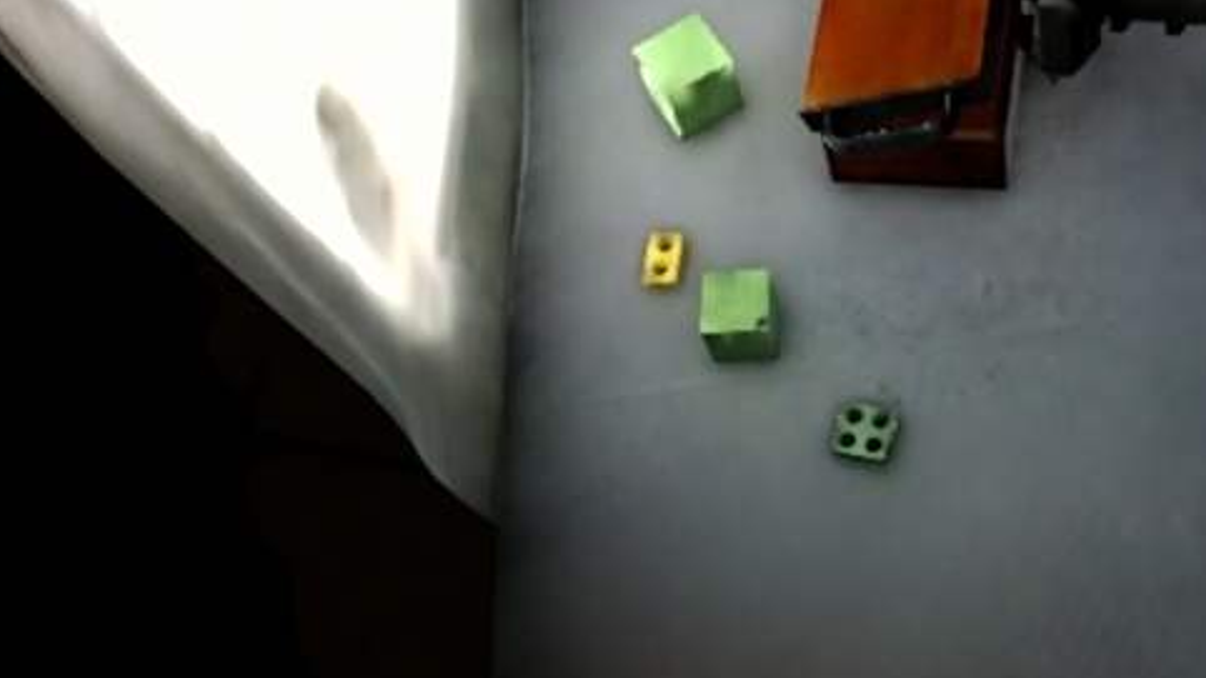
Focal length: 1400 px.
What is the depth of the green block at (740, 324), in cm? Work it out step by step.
True size ≈ 7.0 cm
Edge pixels: (740, 270), (740, 362)
Apparent size = 362 - 270 = 92 px
Distance = focal length × true size / apparent size = 1400 × 7.0 / 92 = 106.5 cm
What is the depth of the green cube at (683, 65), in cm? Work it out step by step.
True size ≈ 8.3 cm
Edge pixels: (663, 31), (717, 122)
Apparent size = √((717 - 663)² + (122 - 31)²) = 106 px
Distance = focal length × true size / apparent size = 1400 × 8.3 / 106 = 109.6 cm
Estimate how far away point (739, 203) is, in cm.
112.3
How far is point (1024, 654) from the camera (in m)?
0.94
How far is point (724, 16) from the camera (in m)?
1.20
